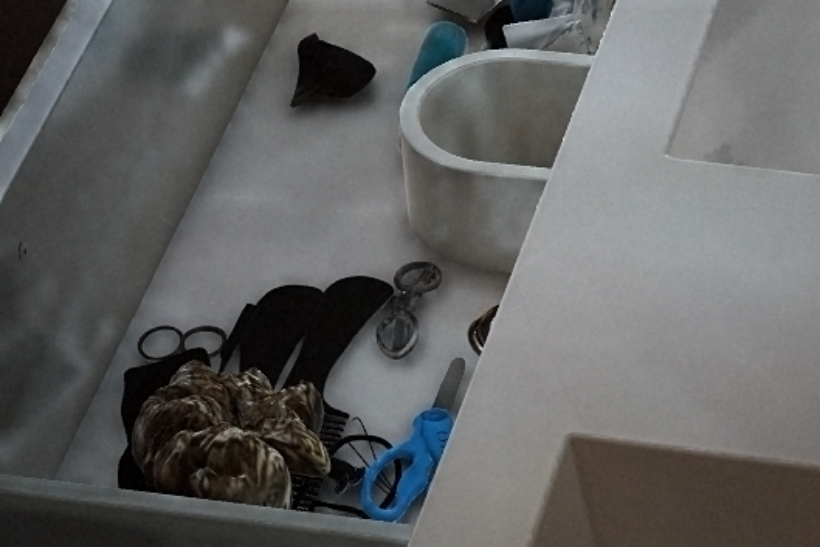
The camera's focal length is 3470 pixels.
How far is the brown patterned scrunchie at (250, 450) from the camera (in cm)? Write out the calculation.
True size ≈ 9.9 cm
Edge pixels: (135, 421), (323, 445)
Size in the image = √((323 − 135)² + (445 − 421)²) = 190 px
Distance from the camera = focal length × true size ÷ size in the image = 3470 × 9.9 ÷ 190 = 180.8 cm
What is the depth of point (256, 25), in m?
2.123
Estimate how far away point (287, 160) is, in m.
2.057
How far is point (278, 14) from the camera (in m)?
2.165
